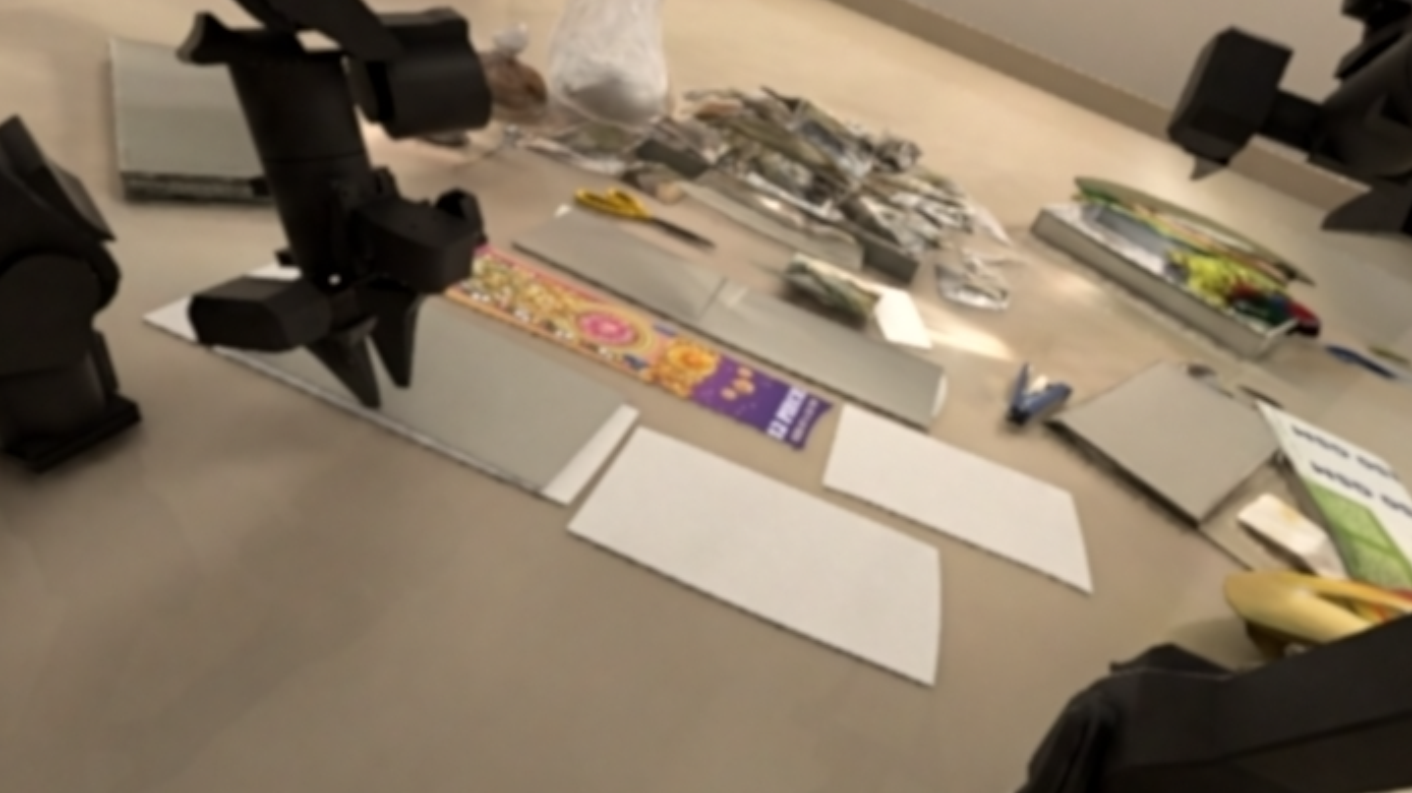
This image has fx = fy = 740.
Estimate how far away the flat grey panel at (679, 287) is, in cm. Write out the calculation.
True size ≈ 45.4 cm
Edges: (537, 226), (935, 398)
Size in the image = √((935 - 537)² + (398 - 226)²) = 434 px
Depth = focal length × true size / size in the image = 740 × 45.4 / 434 = 77.4 cm
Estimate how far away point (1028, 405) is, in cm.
76.8
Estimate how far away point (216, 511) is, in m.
0.422
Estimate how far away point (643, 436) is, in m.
0.580
